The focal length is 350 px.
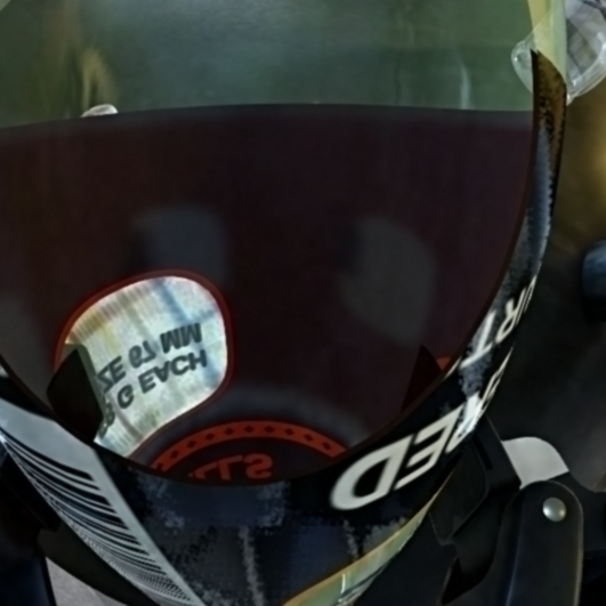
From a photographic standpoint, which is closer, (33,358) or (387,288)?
(33,358)

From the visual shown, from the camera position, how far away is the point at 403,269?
7.1cm

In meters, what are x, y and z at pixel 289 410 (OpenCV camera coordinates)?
(-0.004, 0.036, 0.114)

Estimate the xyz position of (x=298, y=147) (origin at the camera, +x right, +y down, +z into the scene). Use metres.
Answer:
(-0.001, -0.035, 0.074)

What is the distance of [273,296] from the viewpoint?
0.307ft

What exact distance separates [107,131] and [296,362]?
0.260 feet

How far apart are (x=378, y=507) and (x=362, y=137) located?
67mm

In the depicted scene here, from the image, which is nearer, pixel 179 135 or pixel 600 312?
pixel 179 135

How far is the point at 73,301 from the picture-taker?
6.1 cm

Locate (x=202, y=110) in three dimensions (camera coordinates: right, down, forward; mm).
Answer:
(-22, -43, 68)

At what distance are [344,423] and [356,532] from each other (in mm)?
84

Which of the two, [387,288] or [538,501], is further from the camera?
[387,288]

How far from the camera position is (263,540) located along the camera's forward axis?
1.9 centimetres

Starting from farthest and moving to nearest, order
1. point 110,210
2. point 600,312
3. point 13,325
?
point 600,312 > point 110,210 > point 13,325

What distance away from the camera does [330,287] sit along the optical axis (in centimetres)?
8.7

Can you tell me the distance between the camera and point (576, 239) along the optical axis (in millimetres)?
287

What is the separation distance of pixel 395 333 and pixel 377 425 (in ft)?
0.098

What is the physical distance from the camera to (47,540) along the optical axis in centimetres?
22.2

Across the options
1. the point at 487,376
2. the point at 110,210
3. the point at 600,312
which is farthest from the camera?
the point at 600,312

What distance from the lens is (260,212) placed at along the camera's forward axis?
0.082 meters

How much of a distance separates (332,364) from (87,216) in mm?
73

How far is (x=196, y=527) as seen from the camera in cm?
1.7

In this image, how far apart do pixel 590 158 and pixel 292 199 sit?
44.3 centimetres
